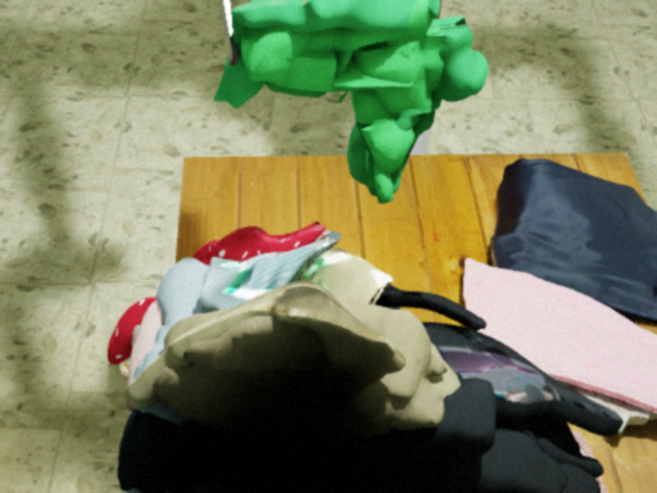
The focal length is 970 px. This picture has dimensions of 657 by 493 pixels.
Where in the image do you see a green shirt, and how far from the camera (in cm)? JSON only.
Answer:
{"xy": [298, 59], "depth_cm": 89.5}

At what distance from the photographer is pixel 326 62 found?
0.897m

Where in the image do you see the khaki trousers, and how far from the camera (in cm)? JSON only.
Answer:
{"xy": [297, 371], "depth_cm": 88.6}

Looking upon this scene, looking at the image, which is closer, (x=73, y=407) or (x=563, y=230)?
(x=563, y=230)

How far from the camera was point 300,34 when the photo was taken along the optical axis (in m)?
0.884

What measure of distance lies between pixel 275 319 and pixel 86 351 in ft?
5.526

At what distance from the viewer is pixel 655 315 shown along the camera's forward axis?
1.423 m

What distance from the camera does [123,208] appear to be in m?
2.805

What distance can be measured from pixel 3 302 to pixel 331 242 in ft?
5.587

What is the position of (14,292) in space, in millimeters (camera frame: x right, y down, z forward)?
(-826, 120, 2557)

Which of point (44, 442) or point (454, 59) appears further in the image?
point (44, 442)

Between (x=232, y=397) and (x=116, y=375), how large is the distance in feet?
5.007

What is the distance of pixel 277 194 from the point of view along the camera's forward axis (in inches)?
64.06

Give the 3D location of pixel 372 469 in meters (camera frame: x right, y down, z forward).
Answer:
(0.045, 0.229, 0.998)

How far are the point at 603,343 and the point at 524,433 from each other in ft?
1.143

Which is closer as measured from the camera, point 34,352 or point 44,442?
point 44,442

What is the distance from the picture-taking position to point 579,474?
1.088 metres

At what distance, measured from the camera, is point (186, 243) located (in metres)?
1.536

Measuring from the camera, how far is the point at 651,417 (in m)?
1.293
